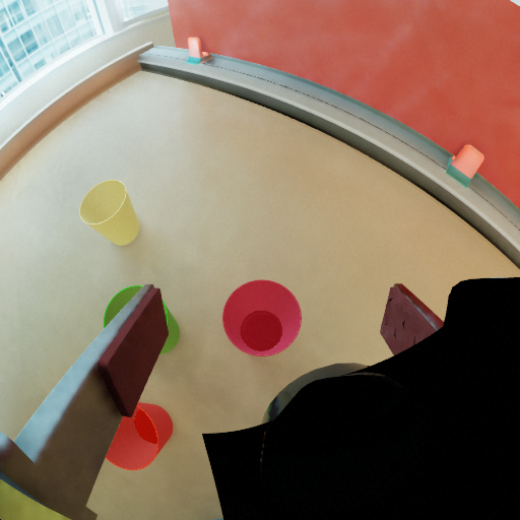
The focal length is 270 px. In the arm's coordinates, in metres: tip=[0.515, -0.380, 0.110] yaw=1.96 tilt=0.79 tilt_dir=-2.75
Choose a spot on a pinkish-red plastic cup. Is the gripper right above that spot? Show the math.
Pinkish-red plastic cup: pixel (247, 324)
Going straight down, the gripper lands at: (265, 354)
Error right in the image: about -0.021 m
Error up in the image: about 0.041 m
Image right, in the arm's axes = (cos(yaw), sin(yaw)) = (cos(1.96), sin(1.96)) = (-0.379, 0.925)
Image up, in the arm's axes = (-sin(yaw), cos(yaw)) = (-0.925, -0.379)
Move = error right * image right + error up * image up = -0.021 * (-0.379, 0.925) + 0.041 * (-0.925, -0.379) = (-0.030, -0.035) m
Target = tip + move = (0.515, -0.380) + (-0.030, -0.035) = (0.485, -0.415) m
Length of the move = sqrt((-0.030)^2 + (-0.035)^2) = 0.046 m
Lined up (within 0.02 m)? 0.046 >= 0.02, so no
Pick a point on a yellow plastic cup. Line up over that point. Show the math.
Yellow plastic cup: pixel (108, 220)
Going straight down, the gripper lands at: (265, 354)
Error right in the image: about -0.200 m
Error up in the image: about 0.149 m
Image right, in the arm's axes = (cos(yaw), sin(yaw)) = (cos(1.96), sin(1.96)) = (-0.379, 0.925)
Image up, in the arm's axes = (-sin(yaw), cos(yaw)) = (-0.925, -0.379)
Move = error right * image right + error up * image up = -0.200 * (-0.379, 0.925) + 0.149 * (-0.925, -0.379) = (-0.062, -0.241) m
Target = tip + move = (0.515, -0.380) + (-0.062, -0.241) = (0.453, -0.621) m
Length of the move = sqrt((-0.062)^2 + (-0.241)^2) = 0.249 m
Lined up to begin with (within 0.02 m)? 0.249 >= 0.02, so no
